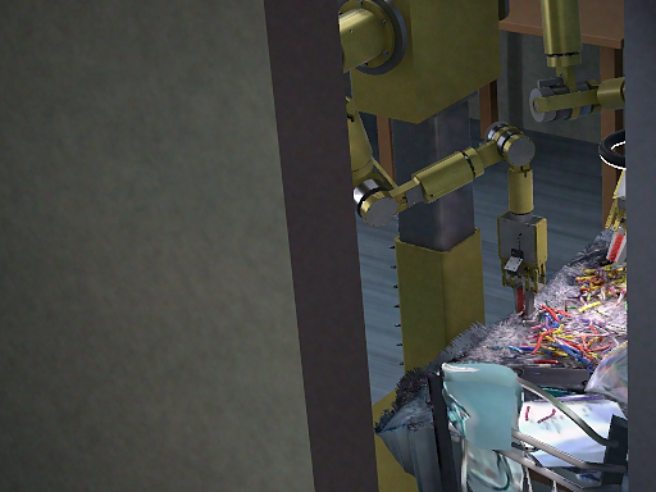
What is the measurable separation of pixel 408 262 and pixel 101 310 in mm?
1706

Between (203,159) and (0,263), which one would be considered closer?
(203,159)

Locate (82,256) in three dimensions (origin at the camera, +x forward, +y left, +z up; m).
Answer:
(2.003, 0.287, -0.013)

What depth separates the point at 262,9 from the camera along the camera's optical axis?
1.67 meters

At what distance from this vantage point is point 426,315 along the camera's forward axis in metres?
3.70

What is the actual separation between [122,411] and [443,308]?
65.22 inches

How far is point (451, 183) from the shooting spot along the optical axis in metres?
3.35

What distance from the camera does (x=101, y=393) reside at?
2.09m

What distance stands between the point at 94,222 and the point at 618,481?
1292mm

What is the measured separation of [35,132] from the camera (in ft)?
6.45

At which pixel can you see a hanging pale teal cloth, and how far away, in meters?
(492, 417), 2.957 meters

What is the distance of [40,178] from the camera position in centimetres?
199.5

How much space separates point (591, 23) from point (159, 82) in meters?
3.42

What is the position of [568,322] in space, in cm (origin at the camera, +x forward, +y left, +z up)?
(349.7, -49.1, -15.6)

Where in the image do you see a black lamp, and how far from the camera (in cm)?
(606, 145), 331.3 cm

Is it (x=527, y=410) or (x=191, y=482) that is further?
(x=527, y=410)

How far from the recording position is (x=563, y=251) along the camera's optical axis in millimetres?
5337

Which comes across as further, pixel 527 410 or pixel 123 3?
pixel 527 410

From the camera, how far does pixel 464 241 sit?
143.37 inches
